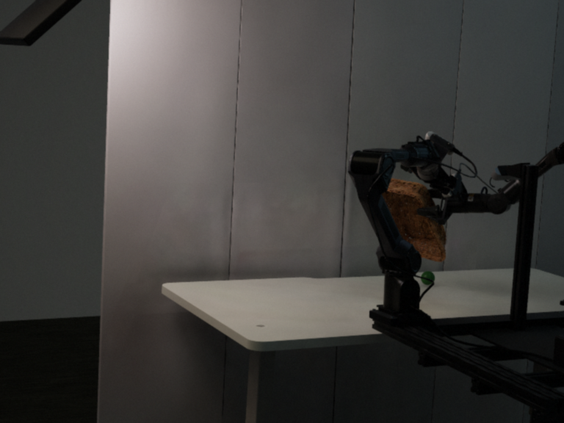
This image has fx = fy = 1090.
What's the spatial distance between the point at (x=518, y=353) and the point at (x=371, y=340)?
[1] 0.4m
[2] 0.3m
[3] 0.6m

1

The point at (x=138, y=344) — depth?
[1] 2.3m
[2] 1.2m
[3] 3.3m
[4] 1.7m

3

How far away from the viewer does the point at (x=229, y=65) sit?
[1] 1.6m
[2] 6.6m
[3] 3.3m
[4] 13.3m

3

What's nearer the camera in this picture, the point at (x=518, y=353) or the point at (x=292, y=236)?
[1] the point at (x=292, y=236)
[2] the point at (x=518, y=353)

2

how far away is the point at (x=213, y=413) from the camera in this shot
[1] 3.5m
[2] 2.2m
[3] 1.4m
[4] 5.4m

1

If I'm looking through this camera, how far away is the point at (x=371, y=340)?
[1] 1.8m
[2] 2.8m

2

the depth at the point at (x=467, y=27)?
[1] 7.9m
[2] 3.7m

2

